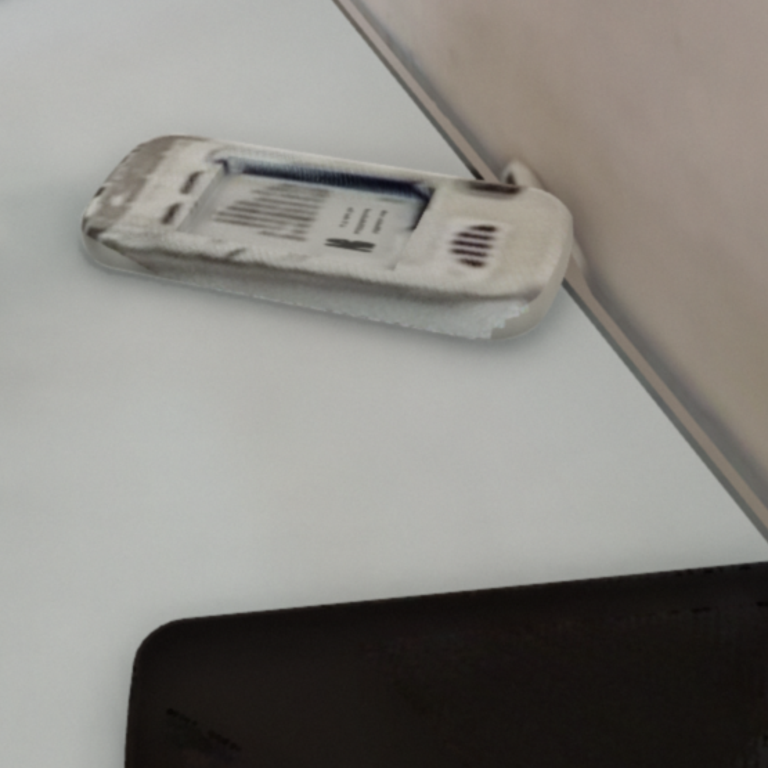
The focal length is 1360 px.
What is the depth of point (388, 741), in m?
0.234
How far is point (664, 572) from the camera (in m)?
0.248
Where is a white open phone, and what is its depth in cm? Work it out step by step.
Position in the image: (260, 244)
Opposite edges: (91, 199), (564, 273)
Span in the image = √((564 - 91)² + (273 - 199)²) = 479 px
Physical span ≈ 11.9 cm
Depth = focal length · physical span / span in the image = 1360 · 11.9 / 479 = 33.8 cm
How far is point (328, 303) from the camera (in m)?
0.320
